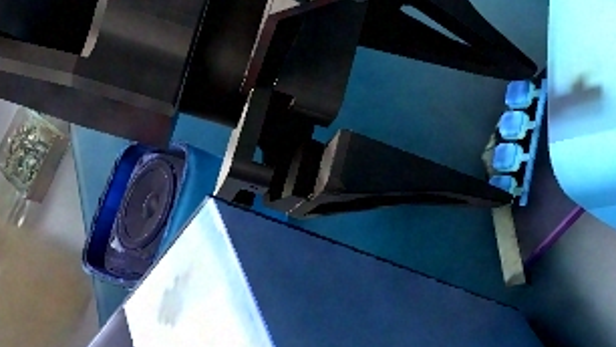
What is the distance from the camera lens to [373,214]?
36.4cm

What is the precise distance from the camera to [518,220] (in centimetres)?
29.6

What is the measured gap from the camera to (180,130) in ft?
1.71

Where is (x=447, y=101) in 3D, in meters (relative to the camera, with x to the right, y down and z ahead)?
(0.063, -0.032, 0.352)

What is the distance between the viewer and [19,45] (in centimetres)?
24.0

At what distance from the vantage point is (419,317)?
0.22 meters

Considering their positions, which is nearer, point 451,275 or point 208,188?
point 451,275

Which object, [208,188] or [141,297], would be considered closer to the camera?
[141,297]

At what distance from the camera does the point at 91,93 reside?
0.24m

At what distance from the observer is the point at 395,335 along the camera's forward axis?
0.20m

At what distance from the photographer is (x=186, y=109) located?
26.9cm

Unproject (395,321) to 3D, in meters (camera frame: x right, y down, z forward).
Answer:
(0.023, 0.039, 0.210)

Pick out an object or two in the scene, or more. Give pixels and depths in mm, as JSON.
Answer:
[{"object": "button strip", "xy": [522, 122], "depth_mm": 296}]

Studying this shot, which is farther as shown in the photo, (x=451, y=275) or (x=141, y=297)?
(x=451, y=275)

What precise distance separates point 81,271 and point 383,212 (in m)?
1.85

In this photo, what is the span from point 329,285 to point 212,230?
33 mm

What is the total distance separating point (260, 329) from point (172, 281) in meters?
0.04

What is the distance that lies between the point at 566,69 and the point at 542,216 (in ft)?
0.29
